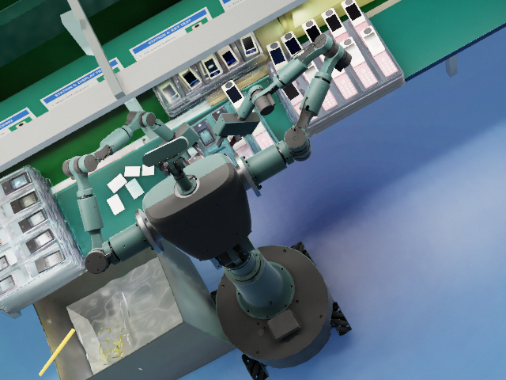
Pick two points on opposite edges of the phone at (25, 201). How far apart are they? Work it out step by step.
Physical size ≈ 10.7 cm
Endpoints: (11, 208), (37, 196)
Apparent size = √((37 − 11)² + (208 − 196)²) = 29 px
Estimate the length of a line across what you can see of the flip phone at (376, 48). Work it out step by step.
Physical size ≈ 20.6 cm
Endpoints: (364, 28), (391, 74)
Apparent size = √((391 − 364)² + (74 − 28)²) = 53 px
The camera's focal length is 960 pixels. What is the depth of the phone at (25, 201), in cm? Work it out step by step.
Depth = focal length × physical size ÷ apparent size = 960 × 10.7 ÷ 29 = 354.2 cm
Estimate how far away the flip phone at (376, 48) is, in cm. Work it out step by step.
Depth = focal length × physical size ÷ apparent size = 960 × 20.6 ÷ 53 = 373.1 cm
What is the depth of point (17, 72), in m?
4.04
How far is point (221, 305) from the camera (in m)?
4.05
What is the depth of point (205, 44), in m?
2.94
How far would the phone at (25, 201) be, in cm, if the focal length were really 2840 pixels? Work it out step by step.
Depth = focal length × physical size ÷ apparent size = 2840 × 10.7 ÷ 29 = 1047.9 cm
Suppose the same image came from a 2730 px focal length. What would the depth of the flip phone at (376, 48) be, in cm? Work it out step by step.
Depth = focal length × physical size ÷ apparent size = 2730 × 20.6 ÷ 53 = 1061.1 cm
